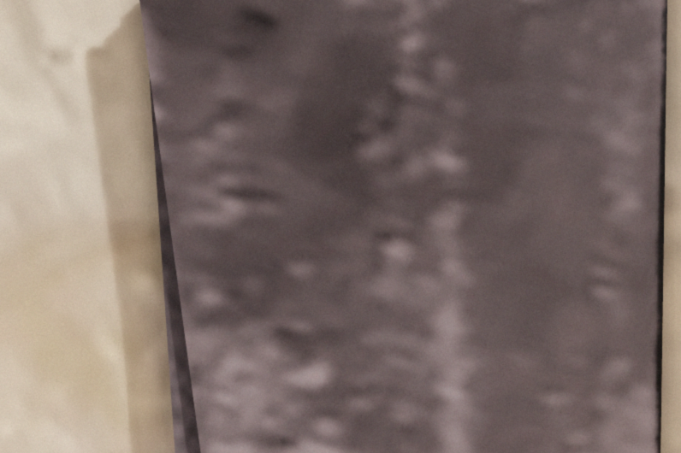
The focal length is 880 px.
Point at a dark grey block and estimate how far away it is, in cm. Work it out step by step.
Location: (374, 99)
Edge pixels: (160, 235), (663, 235)
Size in pixels = 663 − 160 = 503 px
Real size ≈ 6.6 cm
Distance = focal length × real size / size in pixels = 880 × 6.6 / 503 = 11.5 cm
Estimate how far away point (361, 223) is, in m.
0.12
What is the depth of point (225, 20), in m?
0.11
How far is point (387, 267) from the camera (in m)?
0.12
